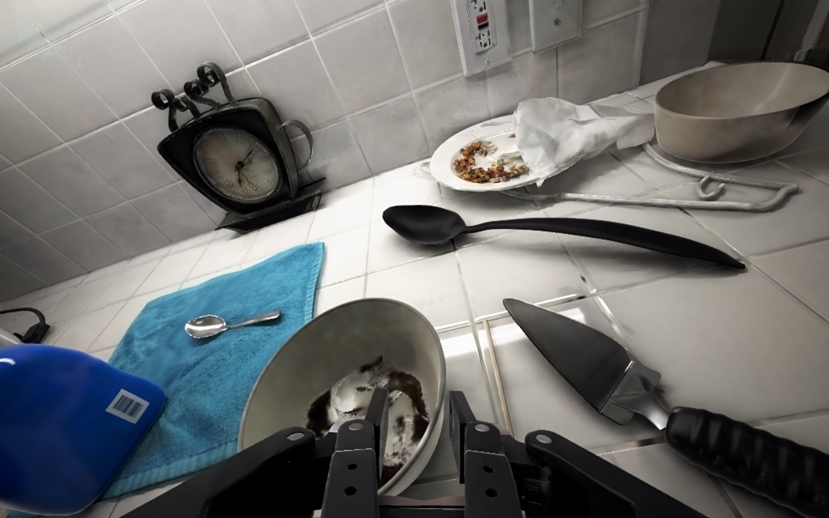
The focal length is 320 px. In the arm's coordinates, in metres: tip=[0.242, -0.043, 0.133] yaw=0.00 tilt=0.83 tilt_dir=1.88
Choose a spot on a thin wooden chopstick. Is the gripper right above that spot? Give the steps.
Thin wooden chopstick: pixel (509, 424)
Where the gripper would land: (460, 465)
Offset right in the picture: about 0.037 m
Offset up in the picture: about 0.020 m
Picture right, in the arm's axes = (cos(yaw), sin(yaw)) = (cos(0.00), sin(0.00)) = (1.000, 0.000)
Picture up, in the arm's axes = (-sin(yaw), cos(yaw)) = (0.000, 1.000)
Move = offset right * picture right + offset up * picture up = 0.037 * (1.000, 0.000) + 0.020 * (0.000, 1.000) = (0.037, 0.020) m
Goal = tip + move = (0.242, -0.043) + (0.037, 0.020) = (0.279, -0.023) m
Length of the move = sqrt(0.037^2 + 0.020^2) = 0.042 m
Lined up (within 0.02 m)? 0.042 >= 0.02, so no
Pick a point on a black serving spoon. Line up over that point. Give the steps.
Black serving spoon: pixel (414, 229)
Where the gripper would land: (460, 465)
Offset right in the picture: about -0.030 m
Offset up in the picture: about 0.263 m
Picture right, in the arm's axes = (cos(yaw), sin(yaw)) = (cos(0.00), sin(0.00)) = (1.000, 0.000)
Picture up, in the arm's axes = (-sin(yaw), cos(yaw)) = (0.000, 1.000)
Move = offset right * picture right + offset up * picture up = -0.030 * (1.000, 0.000) + 0.263 * (0.000, 1.000) = (-0.030, 0.263) m
Goal = tip + move = (0.242, -0.043) + (-0.030, 0.263) = (0.212, 0.220) m
Length of the move = sqrt((-0.030)^2 + 0.263^2) = 0.265 m
Lined up before moving (within 0.02 m)? 0.265 >= 0.02, so no
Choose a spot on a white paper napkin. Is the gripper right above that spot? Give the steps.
White paper napkin: pixel (545, 150)
Where the gripper would land: (460, 465)
Offset right in the picture: about 0.144 m
Offset up in the picture: about 0.302 m
Picture right, in the arm's axes = (cos(yaw), sin(yaw)) = (cos(0.00), sin(0.00)) = (1.000, 0.000)
Picture up, in the arm's axes = (-sin(yaw), cos(yaw)) = (0.000, 1.000)
Move = offset right * picture right + offset up * picture up = 0.144 * (1.000, 0.000) + 0.302 * (0.000, 1.000) = (0.144, 0.302) m
Goal = tip + move = (0.242, -0.043) + (0.144, 0.302) = (0.386, 0.259) m
Length of the move = sqrt(0.144^2 + 0.302^2) = 0.335 m
Lined up (within 0.02 m)? 0.335 >= 0.02, so no
